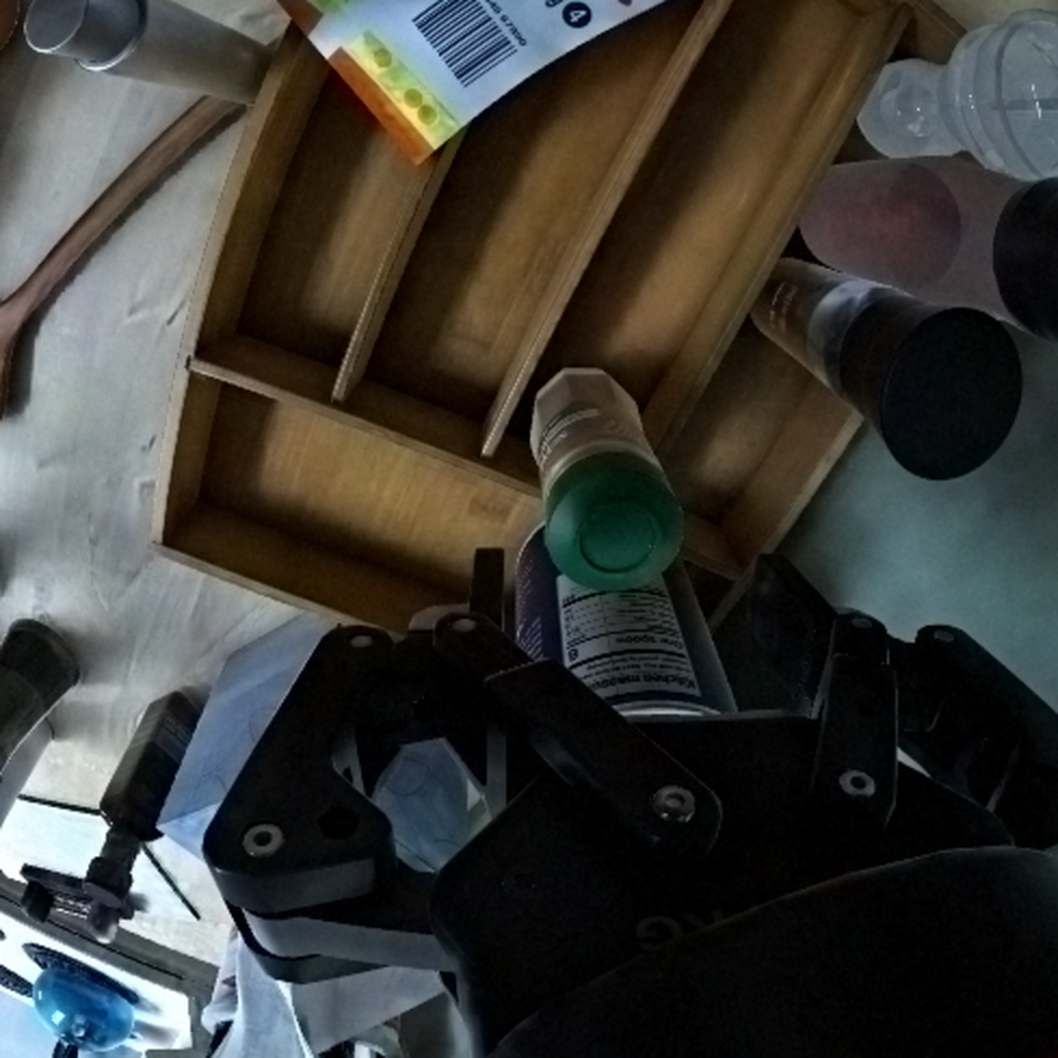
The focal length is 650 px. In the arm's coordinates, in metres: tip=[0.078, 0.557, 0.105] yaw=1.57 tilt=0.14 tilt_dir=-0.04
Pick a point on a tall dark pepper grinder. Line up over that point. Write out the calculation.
Tall dark pepper grinder: pixel (40, 663)
Where the gripper would land: (618, 539)
Error right in the picture ≈ -0.344 m
Error up in the picture ≈ -0.156 m
Picture right, in the arm's axes = (cos(yaw), sin(yaw)) = (cos(1.57), sin(1.57)) = (0.001, 1.000)
Picture up, in the arm's axes = (-sin(yaw), cos(yaw)) = (-1.000, 0.001)
Move = error right * picture right + error up * picture up = -0.344 * (0.001, 1.000) + (-0.156) * (-1.000, 0.001) = (0.156, -0.344) m
Goal = tip + move = (0.078, 0.557) + (0.156, -0.344) = (0.234, 0.213) m
Distance to move = sqrt(0.156^2 + (-0.344)^2) = 0.378 m
Lined up already (within 0.02 m)? 0.378 >= 0.02, so no
